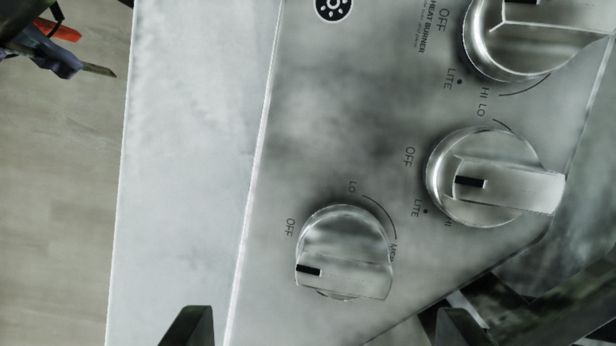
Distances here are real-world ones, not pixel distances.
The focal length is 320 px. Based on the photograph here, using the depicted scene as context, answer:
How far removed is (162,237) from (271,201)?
6.6 centimetres

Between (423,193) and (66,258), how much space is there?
1433 millimetres

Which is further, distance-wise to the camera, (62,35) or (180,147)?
(62,35)

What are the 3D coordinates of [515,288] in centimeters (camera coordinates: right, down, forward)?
(12.6, 7.0, 19.6)

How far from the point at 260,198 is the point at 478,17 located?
0.399ft

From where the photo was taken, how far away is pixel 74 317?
4.041 ft

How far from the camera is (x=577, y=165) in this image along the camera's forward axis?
18.3cm

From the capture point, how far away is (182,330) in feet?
0.249

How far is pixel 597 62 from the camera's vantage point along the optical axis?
0.460 feet

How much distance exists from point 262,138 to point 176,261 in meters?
0.085

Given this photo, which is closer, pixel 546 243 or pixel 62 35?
pixel 546 243

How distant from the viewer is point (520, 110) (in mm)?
146

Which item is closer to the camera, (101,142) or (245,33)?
(245,33)

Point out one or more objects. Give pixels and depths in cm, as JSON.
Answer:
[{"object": "stove knob", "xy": [359, 267], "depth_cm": 12.4}]

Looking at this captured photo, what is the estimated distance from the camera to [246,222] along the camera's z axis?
0.549 feet

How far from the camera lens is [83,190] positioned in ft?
3.747

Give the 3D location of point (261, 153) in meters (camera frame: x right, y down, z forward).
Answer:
(-0.023, -0.010, 0.161)

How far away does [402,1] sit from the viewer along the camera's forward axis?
5.64 inches
